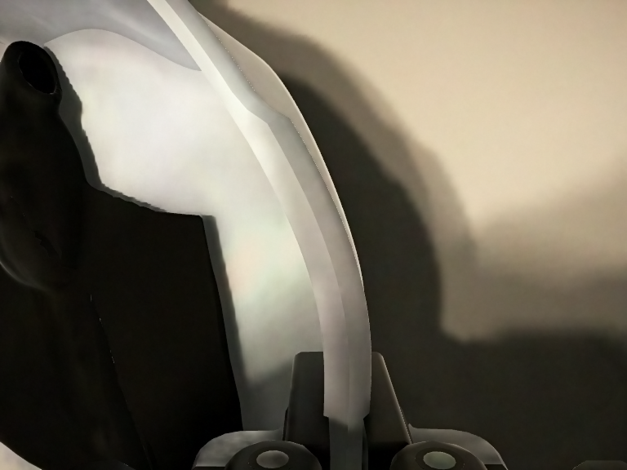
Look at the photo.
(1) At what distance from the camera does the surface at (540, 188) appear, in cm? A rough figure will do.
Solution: 15 cm
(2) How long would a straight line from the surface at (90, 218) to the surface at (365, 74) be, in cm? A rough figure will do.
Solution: 9 cm
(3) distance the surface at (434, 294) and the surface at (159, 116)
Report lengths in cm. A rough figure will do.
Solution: 10 cm
